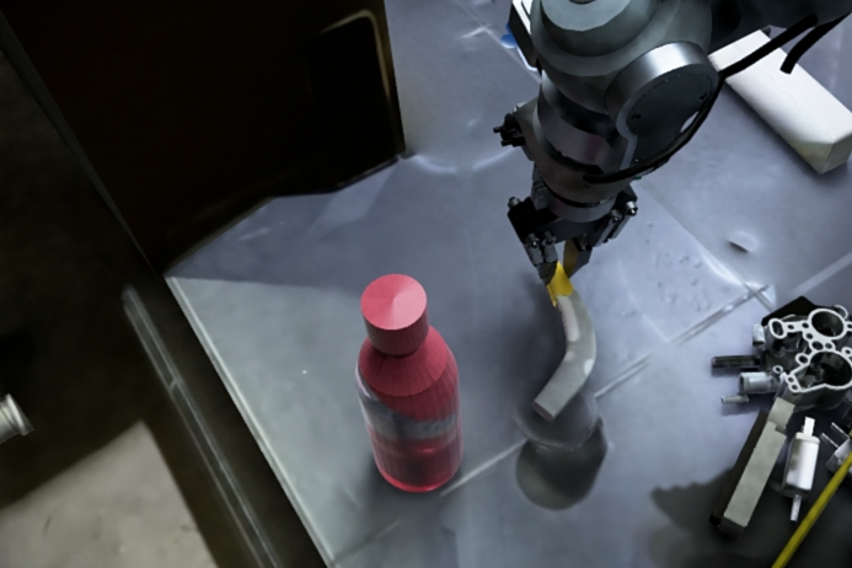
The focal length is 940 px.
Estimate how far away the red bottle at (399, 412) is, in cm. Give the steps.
Real size ≈ 6.5 cm
Endpoints: (364, 419), (459, 402)
Size in the image = √((459 - 364)² + (419 - 402)²) = 97 px
Depth = focal length × real size / size in the image = 940 × 6.5 / 97 = 63.0 cm
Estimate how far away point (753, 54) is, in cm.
48.8
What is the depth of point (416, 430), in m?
0.607
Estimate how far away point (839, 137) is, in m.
0.825
